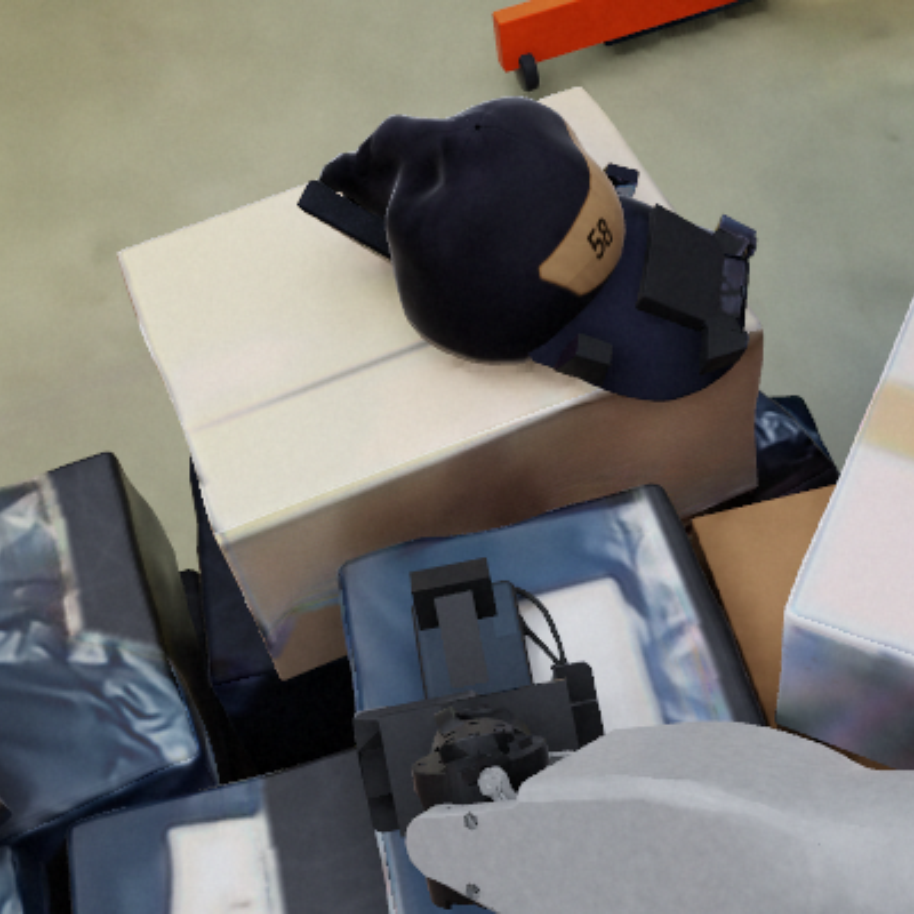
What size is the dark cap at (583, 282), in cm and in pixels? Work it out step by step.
Actual size ≈ 29.3 cm
Opposite edges: (358, 146), (729, 370)
Size in pixels = √((729 - 358)² + (370 - 146)²) = 433 px
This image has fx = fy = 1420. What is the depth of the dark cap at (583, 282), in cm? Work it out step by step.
Depth = focal length × actual size / size in pixels = 1420 × 29.3 / 433 = 96.1 cm
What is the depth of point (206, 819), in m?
1.023
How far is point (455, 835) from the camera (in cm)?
59.0
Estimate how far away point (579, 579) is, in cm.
91.9
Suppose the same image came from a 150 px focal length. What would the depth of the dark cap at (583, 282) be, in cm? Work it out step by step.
Depth = focal length × actual size / size in pixels = 150 × 29.3 / 433 = 10.2 cm
